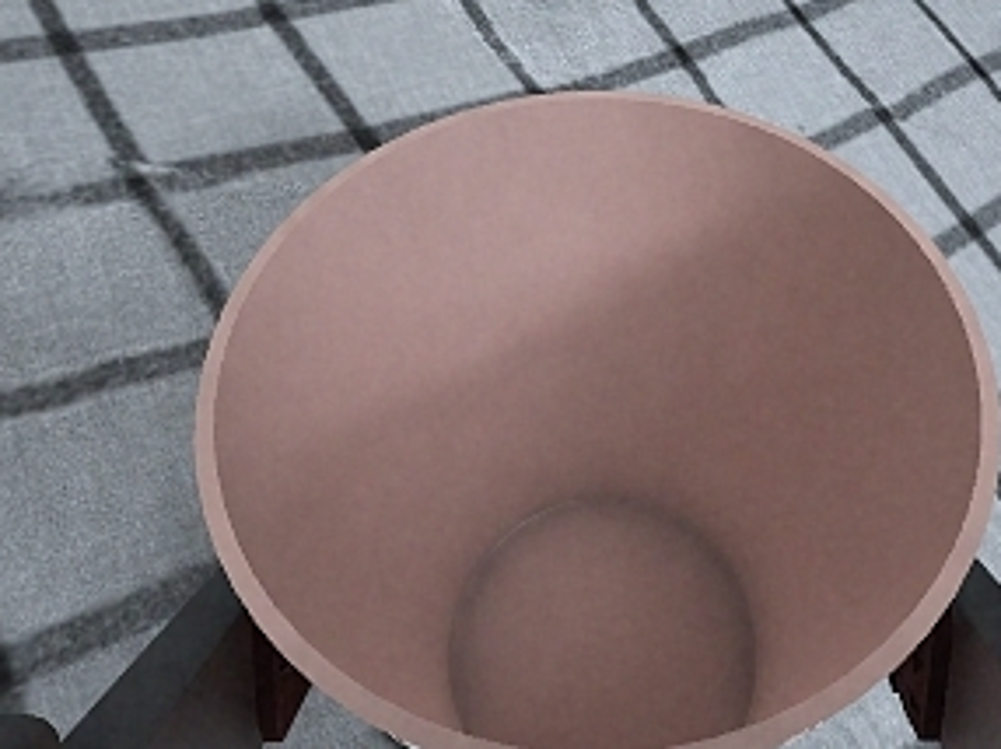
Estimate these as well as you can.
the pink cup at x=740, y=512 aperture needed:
0.073 m
